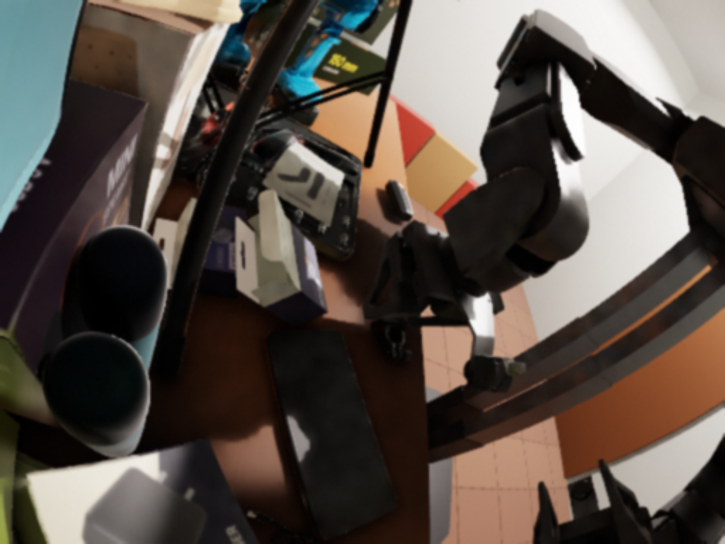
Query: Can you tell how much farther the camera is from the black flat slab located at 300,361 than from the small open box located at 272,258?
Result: About 4.8 cm.
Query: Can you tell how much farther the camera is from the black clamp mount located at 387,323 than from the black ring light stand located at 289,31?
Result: About 19.1 cm.
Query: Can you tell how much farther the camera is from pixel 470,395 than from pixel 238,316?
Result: About 45.7 cm.
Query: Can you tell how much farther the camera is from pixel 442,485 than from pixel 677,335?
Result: About 56.7 cm.
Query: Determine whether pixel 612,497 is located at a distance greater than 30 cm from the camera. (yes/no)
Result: No.
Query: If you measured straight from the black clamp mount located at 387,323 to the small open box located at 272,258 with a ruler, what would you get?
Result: About 16.1 cm.
